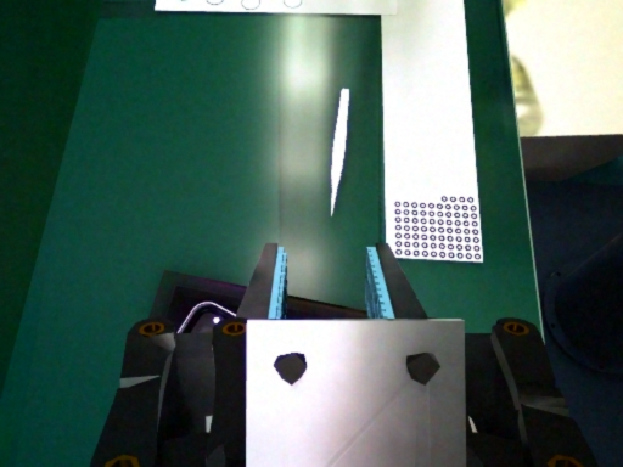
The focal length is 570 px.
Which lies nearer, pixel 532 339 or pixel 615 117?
pixel 532 339

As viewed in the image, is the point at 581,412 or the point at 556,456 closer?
the point at 556,456

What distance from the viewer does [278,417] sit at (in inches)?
2.76

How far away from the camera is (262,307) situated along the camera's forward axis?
160 millimetres

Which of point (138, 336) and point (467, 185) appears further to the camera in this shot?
point (467, 185)

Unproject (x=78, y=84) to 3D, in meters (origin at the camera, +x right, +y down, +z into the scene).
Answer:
(-0.202, -0.129, 0.493)

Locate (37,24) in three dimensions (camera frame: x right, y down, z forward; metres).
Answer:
(-0.250, -0.190, 0.519)

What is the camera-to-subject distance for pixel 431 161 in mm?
463

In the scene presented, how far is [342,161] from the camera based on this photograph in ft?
1.495

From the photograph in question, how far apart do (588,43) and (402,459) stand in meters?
1.074

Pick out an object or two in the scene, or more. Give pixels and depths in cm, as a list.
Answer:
- white sheet (420, 28): 52.0 cm

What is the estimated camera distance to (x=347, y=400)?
7.0 centimetres

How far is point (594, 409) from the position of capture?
2.777 ft

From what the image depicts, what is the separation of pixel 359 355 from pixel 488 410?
0.276ft

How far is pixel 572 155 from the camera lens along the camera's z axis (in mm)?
991

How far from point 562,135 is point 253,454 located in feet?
3.079

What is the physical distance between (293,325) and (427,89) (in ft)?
1.493

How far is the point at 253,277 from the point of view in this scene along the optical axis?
0.177 m
